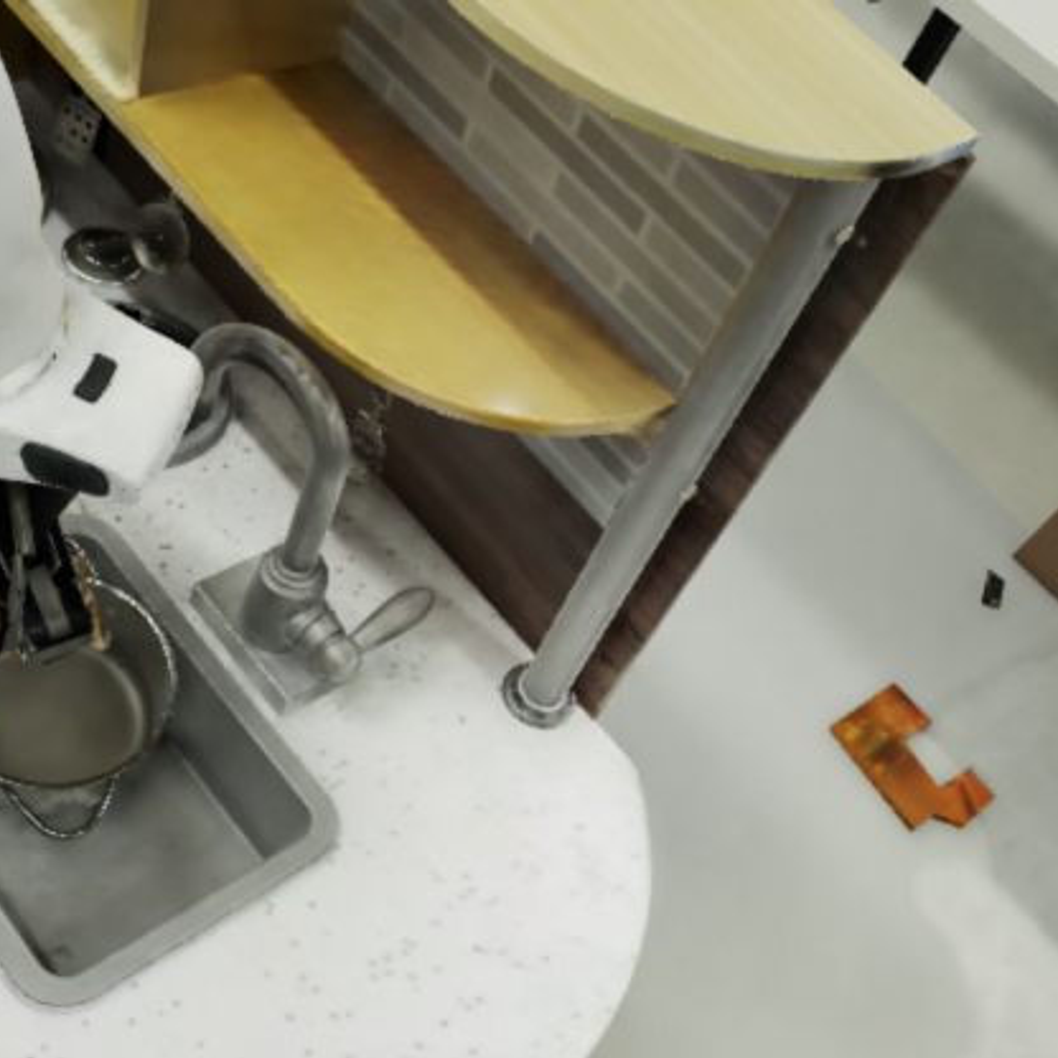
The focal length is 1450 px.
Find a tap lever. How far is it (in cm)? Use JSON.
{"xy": [321, 639], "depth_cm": 77.3}
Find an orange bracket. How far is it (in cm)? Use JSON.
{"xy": [888, 766], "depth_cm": 166.5}
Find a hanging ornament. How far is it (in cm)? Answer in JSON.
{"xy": [359, 464], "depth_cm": 83.3}
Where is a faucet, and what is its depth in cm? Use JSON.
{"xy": [306, 400], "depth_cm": 68.4}
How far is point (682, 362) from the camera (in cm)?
66.1
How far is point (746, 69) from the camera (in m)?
0.510
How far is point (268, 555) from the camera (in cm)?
76.8
